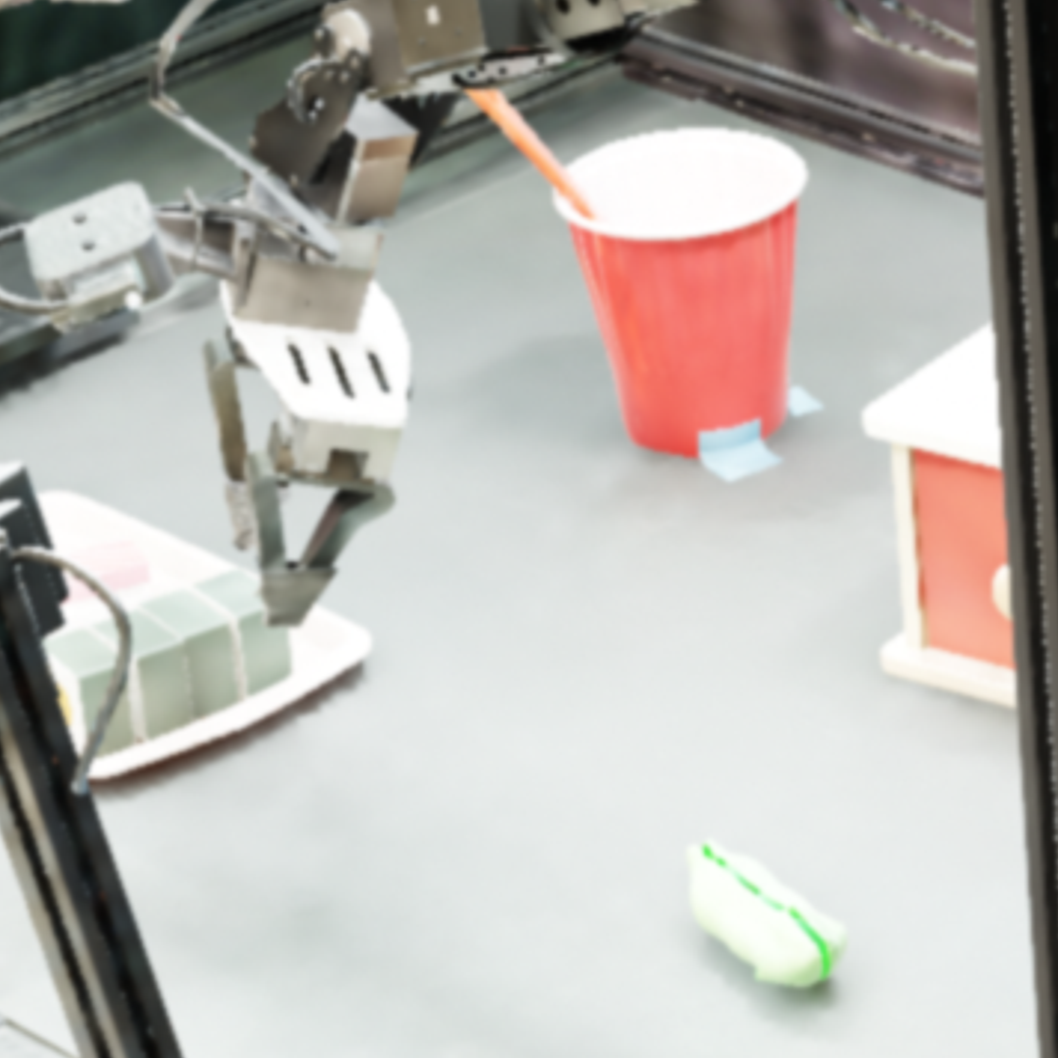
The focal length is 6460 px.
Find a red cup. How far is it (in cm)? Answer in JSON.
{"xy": [705, 283], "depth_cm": 260.2}
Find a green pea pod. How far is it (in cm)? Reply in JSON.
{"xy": [759, 946], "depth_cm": 225.4}
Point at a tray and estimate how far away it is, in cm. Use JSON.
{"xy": [331, 640], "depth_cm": 252.4}
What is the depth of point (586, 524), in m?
2.608
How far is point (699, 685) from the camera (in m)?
2.474
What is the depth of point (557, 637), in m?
2.522
